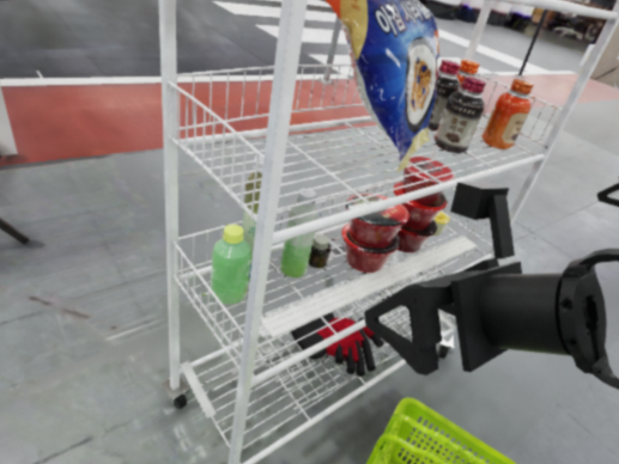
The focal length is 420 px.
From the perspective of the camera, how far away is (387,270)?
0.88m

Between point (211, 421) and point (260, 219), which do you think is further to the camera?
point (211, 421)

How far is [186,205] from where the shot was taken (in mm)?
1610

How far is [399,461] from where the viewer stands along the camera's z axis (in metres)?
0.94

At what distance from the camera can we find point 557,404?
1.15 m

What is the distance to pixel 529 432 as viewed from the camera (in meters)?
1.06

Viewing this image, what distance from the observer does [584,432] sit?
1.09 metres

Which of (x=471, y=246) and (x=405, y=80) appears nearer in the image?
(x=405, y=80)

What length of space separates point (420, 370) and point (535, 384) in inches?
43.55

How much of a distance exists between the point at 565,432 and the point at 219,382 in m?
0.90

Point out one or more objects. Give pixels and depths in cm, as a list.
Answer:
- orange bottle (516, 103): 78.1 cm
- green bottle (231, 270): 69.4 cm
- snack rack (284, 63): 35.2 cm
- snack bag (405, 44): 58.3 cm
- price rail (357, 292): 81.1 cm
- green basket (388, 462): 93.3 cm

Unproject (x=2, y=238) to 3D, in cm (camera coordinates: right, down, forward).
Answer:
(-91.0, 1.9, 131.4)

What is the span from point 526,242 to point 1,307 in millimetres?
1876

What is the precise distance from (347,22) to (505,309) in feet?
1.29

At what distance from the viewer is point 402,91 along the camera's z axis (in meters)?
0.58

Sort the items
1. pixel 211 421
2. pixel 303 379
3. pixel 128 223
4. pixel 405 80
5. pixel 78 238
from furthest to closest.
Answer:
pixel 128 223
pixel 78 238
pixel 303 379
pixel 211 421
pixel 405 80

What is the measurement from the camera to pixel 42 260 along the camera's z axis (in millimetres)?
1270

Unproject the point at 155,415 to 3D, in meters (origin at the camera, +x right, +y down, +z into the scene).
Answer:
(-0.338, 0.404, 0.953)
